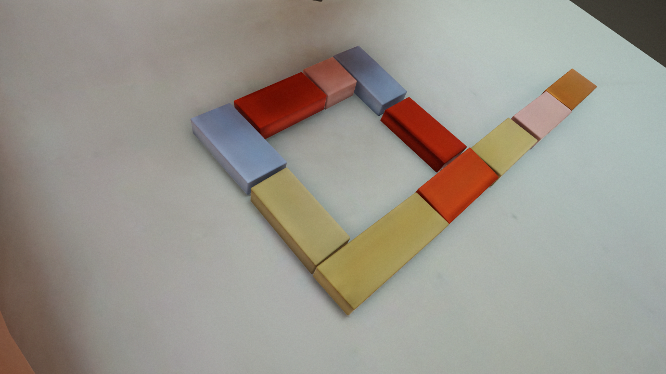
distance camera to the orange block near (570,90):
336 mm.
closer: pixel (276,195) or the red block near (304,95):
Pixel (276,195).
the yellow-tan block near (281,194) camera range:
219 mm.
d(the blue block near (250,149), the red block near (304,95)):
59 mm.
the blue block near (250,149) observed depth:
230 mm.
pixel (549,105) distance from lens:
317 mm.
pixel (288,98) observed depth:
257 mm.
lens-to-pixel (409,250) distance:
216 mm.
